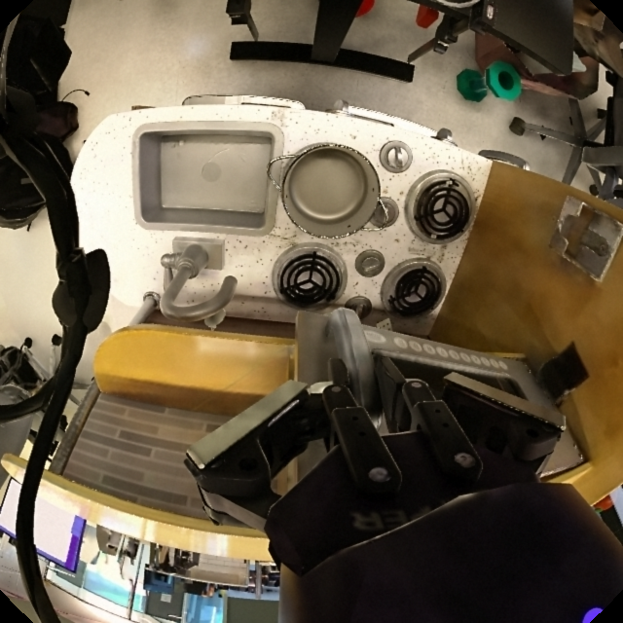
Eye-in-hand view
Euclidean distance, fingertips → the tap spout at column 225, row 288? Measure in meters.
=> Looks like 0.230 meters.
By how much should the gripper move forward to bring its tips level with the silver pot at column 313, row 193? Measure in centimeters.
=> Approx. 28.0 centimeters.
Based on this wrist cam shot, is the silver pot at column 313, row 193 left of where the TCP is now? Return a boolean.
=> true
